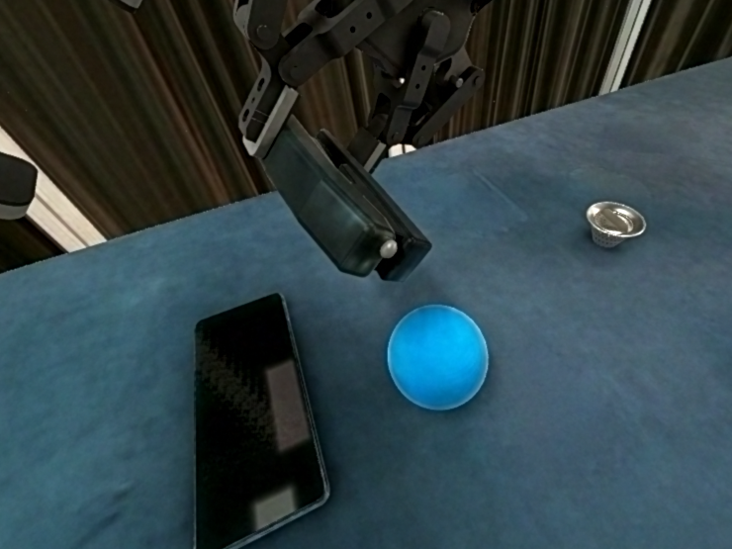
The blue ball has a width of 0.059m.
The estimated width of the silver strainer is 0.042m.
Based on the photo, the length of the black smartphone is estimated at 0.157m.
For the black smartphone, the width is 0.080m.
